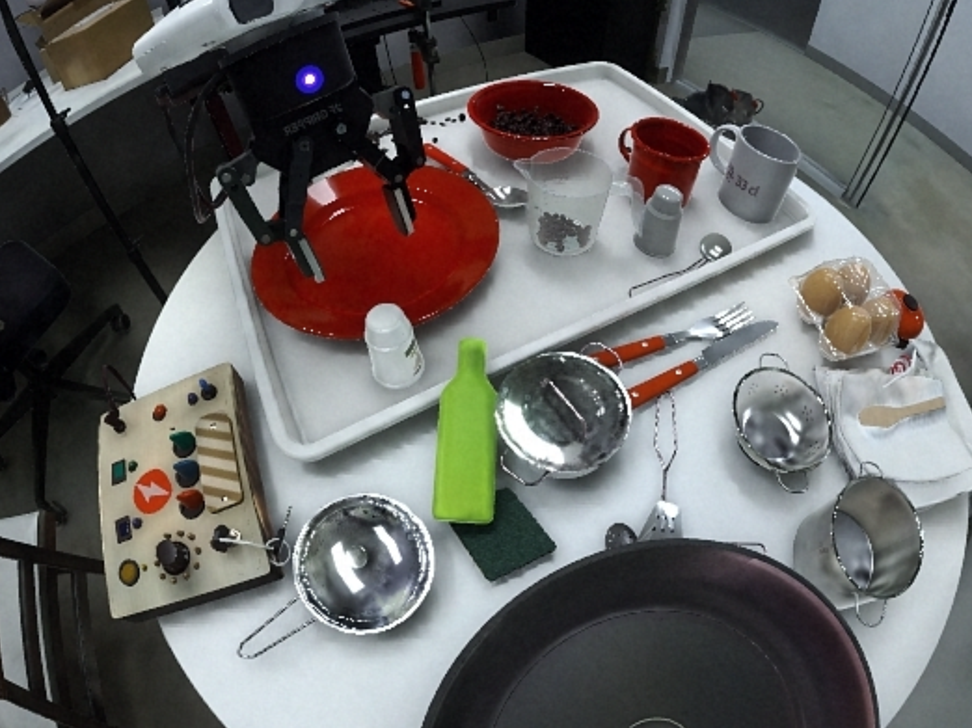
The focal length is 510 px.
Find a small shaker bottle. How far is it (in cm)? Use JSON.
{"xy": [405, 358], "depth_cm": 40.1}
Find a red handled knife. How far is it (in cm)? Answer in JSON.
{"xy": [669, 377], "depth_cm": 42.2}
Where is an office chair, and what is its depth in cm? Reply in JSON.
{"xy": [17, 291], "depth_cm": 87.7}
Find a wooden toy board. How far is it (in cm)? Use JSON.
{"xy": [157, 529], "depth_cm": 33.6}
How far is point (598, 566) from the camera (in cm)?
30.8
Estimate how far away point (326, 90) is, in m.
0.248
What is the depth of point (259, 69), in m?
0.226
